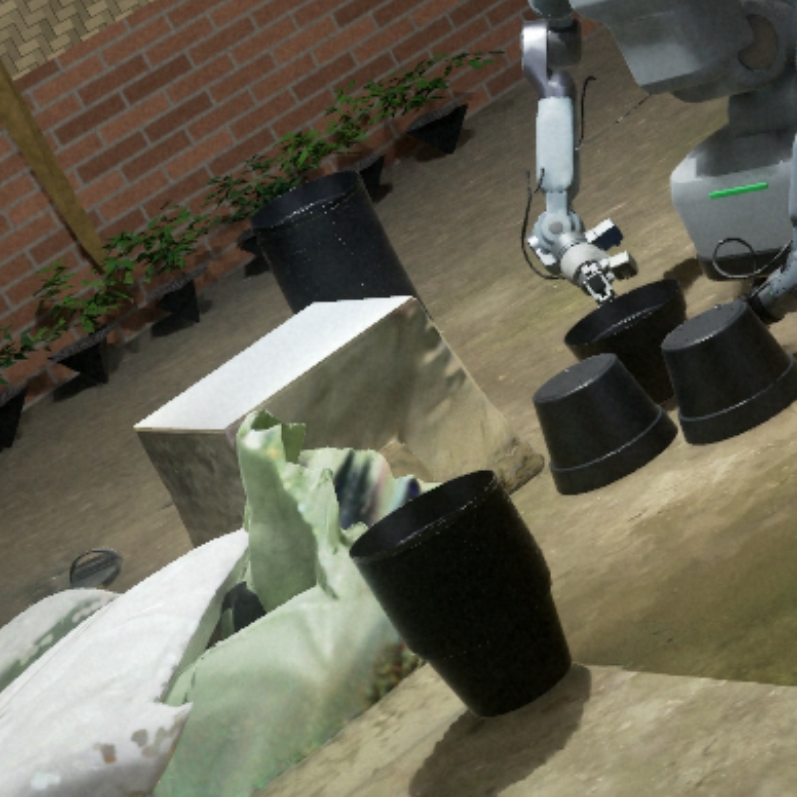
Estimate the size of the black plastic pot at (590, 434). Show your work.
Actual span ~ 18.5 cm
Edge pixels: (546, 447), (649, 395)
Apparent span = sqrt((649 - 546)**2 + (447 - 395)**2) = 115 px
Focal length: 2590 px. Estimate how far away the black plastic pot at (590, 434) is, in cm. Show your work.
Depth = focal length * actual span / apparent span = 2590 * 18.5 / 115 = 416.7 cm
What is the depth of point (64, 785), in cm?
354.2
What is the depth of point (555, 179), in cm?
473.7
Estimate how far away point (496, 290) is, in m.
5.79
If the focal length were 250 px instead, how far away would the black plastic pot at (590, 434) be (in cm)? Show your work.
Depth = focal length * actual span / apparent span = 250 * 18.5 / 115 = 40.2 cm
